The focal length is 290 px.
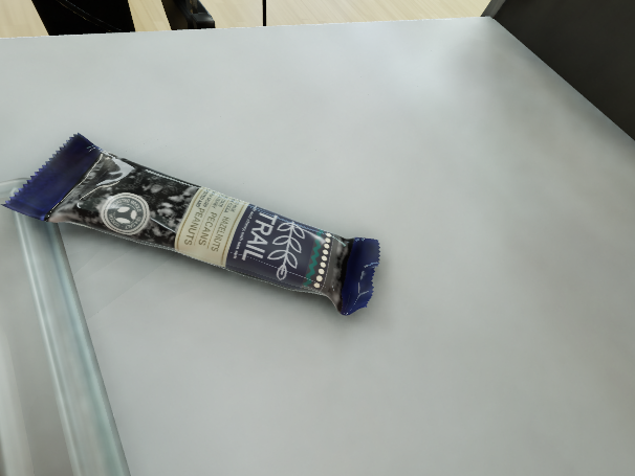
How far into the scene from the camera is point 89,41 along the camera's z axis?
19.1cm

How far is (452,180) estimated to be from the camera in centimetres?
22.1

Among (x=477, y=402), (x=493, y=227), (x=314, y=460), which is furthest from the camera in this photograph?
(x=493, y=227)

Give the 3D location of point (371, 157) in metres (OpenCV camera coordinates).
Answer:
(0.039, -0.058, 0.209)

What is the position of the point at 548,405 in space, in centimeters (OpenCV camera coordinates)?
(12.2, 8.8, 15.7)

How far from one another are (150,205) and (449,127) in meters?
0.238

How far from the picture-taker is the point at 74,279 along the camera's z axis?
126 mm

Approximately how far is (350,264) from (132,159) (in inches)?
5.18

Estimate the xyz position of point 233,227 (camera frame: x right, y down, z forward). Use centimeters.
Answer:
(-3.9, -0.5, 13.5)

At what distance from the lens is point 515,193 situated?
0.233 metres

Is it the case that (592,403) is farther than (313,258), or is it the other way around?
(592,403)

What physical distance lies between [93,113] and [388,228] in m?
0.186

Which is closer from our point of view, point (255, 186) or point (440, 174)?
point (255, 186)

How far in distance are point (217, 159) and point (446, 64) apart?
27.0cm

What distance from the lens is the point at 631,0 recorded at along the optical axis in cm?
29.9

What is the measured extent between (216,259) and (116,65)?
15.8 cm

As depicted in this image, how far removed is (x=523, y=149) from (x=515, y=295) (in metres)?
0.155

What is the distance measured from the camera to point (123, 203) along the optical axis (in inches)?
5.03

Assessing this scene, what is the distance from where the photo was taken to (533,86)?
1.091 feet

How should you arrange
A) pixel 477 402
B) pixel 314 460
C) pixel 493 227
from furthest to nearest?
pixel 493 227
pixel 477 402
pixel 314 460

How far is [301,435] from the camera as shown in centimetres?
12.2

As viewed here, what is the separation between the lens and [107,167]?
5.47 inches

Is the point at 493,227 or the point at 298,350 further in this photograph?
the point at 493,227
